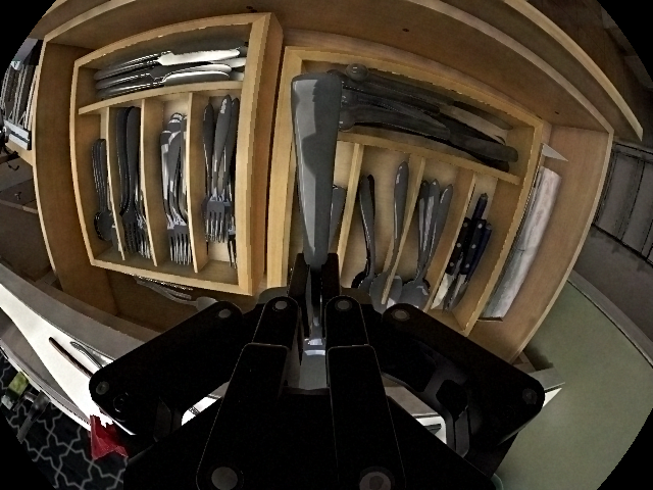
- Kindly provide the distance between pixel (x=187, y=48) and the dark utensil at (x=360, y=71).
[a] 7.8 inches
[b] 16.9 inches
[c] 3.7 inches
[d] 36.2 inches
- [a]
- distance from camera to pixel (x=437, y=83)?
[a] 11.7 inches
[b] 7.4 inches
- [b]
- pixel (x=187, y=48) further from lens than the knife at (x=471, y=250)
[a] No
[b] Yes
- [a]
